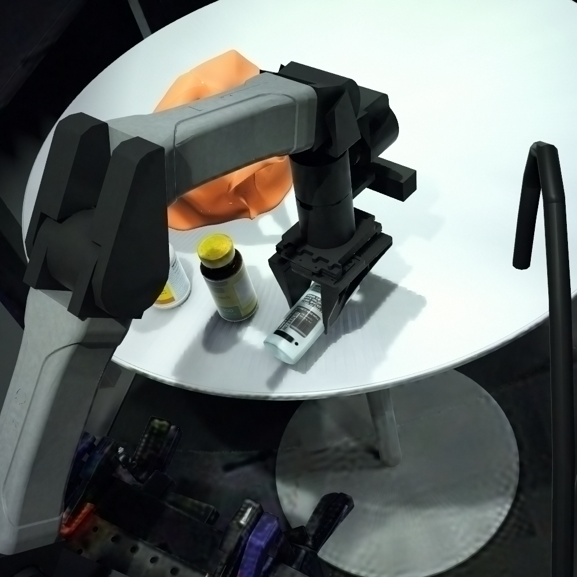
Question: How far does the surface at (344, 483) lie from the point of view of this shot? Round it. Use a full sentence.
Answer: The camera is separated from the surface at (344, 483) by 1.9 m.

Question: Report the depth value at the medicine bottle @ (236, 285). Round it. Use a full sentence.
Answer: Looking through the camera, the medicine bottle @ (236, 285) is about 0.9 m away.

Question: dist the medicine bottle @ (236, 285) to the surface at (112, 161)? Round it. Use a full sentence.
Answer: The surface at (112, 161) lies at a distance from the medicine bottle @ (236, 285) of about 0.4 m.

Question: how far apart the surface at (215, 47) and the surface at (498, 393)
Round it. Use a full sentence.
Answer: Taking depth into account, the surface at (215, 47) and the surface at (498, 393) are 1.1 m apart.

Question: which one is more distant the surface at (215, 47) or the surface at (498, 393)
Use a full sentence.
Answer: In terms of distance to the camera, between the surface at (215, 47) and the surface at (498, 393) the larger belongs to the surface at (498, 393).

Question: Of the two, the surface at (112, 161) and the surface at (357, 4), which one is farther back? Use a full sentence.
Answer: For the surface at (112, 161) versus the surface at (357, 4), the deeper object is the surface at (357, 4).

